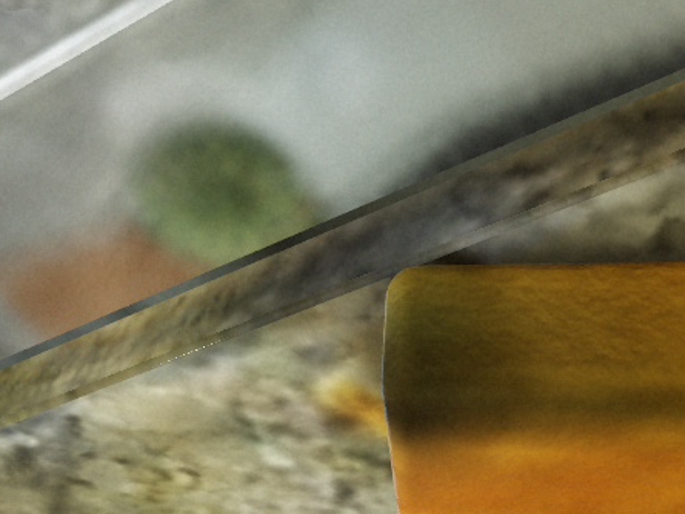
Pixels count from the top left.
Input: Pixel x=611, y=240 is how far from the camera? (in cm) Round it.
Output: Looks like 18 centimetres.
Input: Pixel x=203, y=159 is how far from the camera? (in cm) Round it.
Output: Looks like 25 centimetres.
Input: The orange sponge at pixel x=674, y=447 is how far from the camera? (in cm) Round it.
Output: Looks like 18 centimetres.
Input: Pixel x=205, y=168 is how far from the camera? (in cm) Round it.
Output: Looks like 25 centimetres.
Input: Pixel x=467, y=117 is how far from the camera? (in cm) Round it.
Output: Looks like 20 centimetres.
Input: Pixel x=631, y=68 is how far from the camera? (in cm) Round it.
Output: Looks like 18 centimetres.
